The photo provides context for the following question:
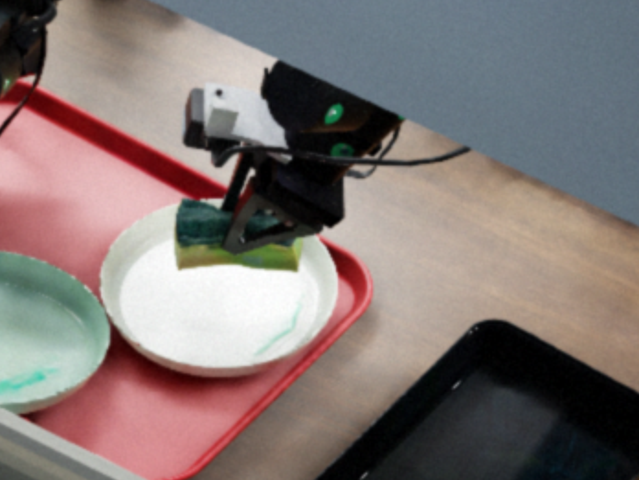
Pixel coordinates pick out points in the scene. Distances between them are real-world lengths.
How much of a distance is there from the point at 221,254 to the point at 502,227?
260 millimetres

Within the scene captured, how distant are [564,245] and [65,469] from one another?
0.784 meters

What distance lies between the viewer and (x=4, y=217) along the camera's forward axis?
9.688 feet

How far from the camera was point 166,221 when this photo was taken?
2.937 meters

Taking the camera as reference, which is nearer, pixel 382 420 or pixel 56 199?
pixel 382 420

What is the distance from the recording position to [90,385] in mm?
2826

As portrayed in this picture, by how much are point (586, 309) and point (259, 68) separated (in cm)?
37.4

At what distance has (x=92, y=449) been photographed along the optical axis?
2.779 m

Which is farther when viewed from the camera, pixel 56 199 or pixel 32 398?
pixel 56 199

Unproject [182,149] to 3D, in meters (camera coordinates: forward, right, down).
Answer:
(3.022, -0.111, -0.073)

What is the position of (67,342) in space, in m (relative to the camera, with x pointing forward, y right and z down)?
(2.847, -0.193, 0.079)

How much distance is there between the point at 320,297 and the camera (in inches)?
114.04

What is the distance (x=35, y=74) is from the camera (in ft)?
9.639

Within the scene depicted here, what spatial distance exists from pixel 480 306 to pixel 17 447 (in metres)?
0.700

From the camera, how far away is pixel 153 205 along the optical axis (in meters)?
2.970

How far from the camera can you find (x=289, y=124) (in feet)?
8.797

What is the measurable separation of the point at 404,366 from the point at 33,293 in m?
0.294

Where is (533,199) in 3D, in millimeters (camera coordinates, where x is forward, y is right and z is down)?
(2995, 172, -32)

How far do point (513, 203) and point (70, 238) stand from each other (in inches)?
14.04

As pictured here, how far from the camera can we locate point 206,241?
9.274ft

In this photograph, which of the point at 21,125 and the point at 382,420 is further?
the point at 21,125
